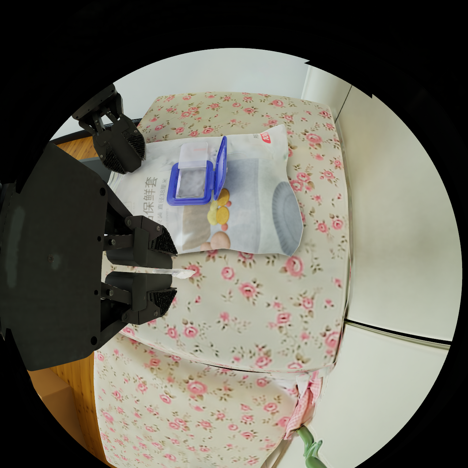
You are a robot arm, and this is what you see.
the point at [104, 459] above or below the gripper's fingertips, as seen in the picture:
Below
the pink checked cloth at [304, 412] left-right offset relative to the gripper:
Right by 6.9 inches
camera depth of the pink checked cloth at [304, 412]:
7.3 inches
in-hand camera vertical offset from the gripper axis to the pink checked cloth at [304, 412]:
Down by 9.3 inches
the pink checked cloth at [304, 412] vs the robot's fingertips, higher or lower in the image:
Lower
